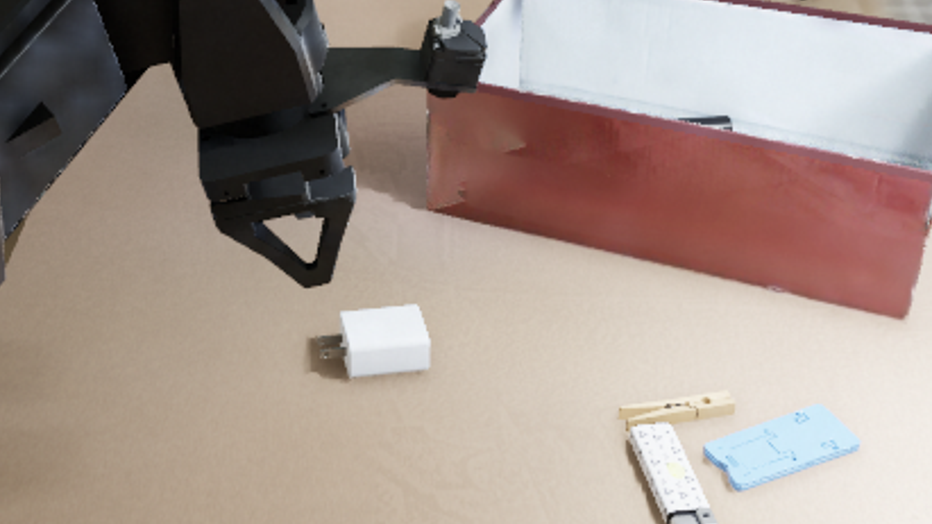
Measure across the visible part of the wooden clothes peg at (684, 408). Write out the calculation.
Actual size ≈ 6.2 cm
Edge pixels: (623, 419), (734, 400)
Size in the image = √((734 - 623)² + (419 - 400)²) = 113 px
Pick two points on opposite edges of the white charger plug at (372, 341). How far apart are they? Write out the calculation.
Actual size ≈ 5.2 cm
Edge pixels: (340, 345), (428, 336)
Size in the image = √((428 - 340)² + (345 - 336)²) = 88 px
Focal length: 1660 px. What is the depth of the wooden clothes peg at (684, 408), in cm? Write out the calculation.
Depth = focal length × actual size / size in the image = 1660 × 6.2 / 113 = 91.1 cm
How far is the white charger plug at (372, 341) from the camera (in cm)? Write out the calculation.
Depth = focal length × actual size / size in the image = 1660 × 5.2 / 88 = 98.1 cm
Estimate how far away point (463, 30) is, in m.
0.76
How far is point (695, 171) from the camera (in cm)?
100.2
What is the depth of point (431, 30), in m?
0.76
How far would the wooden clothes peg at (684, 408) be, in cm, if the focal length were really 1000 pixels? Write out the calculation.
Depth = focal length × actual size / size in the image = 1000 × 6.2 / 113 = 54.9 cm
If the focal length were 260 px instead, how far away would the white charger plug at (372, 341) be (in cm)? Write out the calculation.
Depth = focal length × actual size / size in the image = 260 × 5.2 / 88 = 15.4 cm
